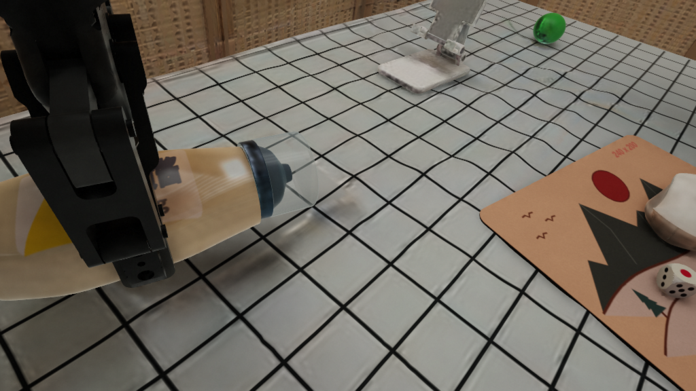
Question: How far from the camera would you say the spot at (x=598, y=60) is?
[A] 0.601 m [B] 1.183 m [C] 0.306 m
Answer: A

Question: Quick check: how far is the white phone stand @ (x=415, y=78) from the white die @ (x=683, y=280)?
[A] 0.597 m [B] 0.313 m
Answer: B

Question: Estimate the camera's range to the spot at (x=625, y=279).
[A] 0.483 m [B] 0.282 m [C] 0.829 m
Answer: B

Question: The white die @ (x=683, y=280) further away than the white phone stand @ (x=415, y=78)?
[A] Yes [B] No
Answer: B

Question: How far away from the viewer does the spot at (x=261, y=319) sit?
[A] 0.882 m [B] 0.229 m [C] 0.450 m [D] 1.730 m
Answer: B

